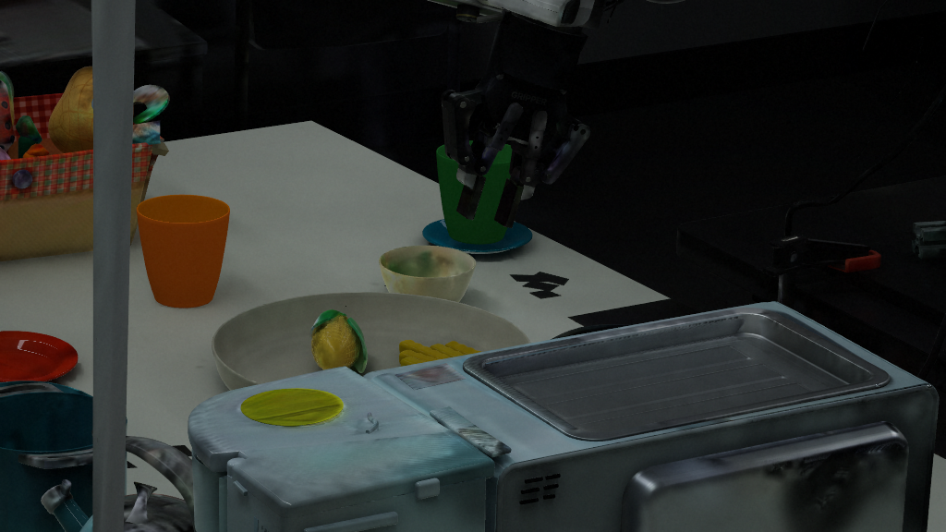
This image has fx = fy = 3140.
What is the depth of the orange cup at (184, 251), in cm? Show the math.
Real size ~ 6.8 cm
Opposite edges: (142, 251), (224, 251)
Apparent size = 224 - 142 = 82 px
Distance = focal length * real size / apparent size = 3140 * 6.8 / 82 = 260.4 cm
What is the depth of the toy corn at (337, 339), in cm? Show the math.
Real size ~ 4.2 cm
Opposite edges: (311, 338), (364, 342)
Apparent size = sqrt((364 - 311)**2 + (342 - 338)**2) = 53 px
Distance = focal length * real size / apparent size = 3140 * 4.2 / 53 = 248.8 cm
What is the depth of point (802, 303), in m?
2.602
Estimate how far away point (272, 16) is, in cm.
447.5
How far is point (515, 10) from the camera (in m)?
2.532
